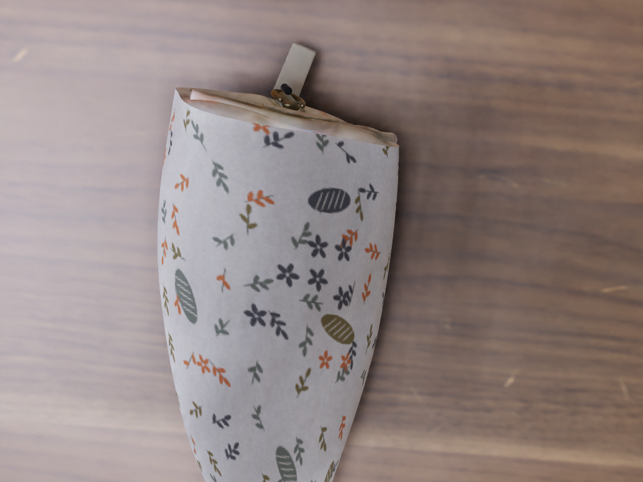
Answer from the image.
Out of the white patterned pen bag at 255,253 and the point at 642,253, which one is the farther away? -> the point at 642,253
please estimate depth for the point at 632,179 -> 23.2 centimetres
Find the depth of the point at 569,72. -> 22.4 centimetres
Find the real distance, not the image one, between the point at 448,303 and the white patterned pen bag at 255,253. -> 8.0 centimetres
Tell me the distance from the viewpoint to the point at 185,187. -> 17.5 centimetres
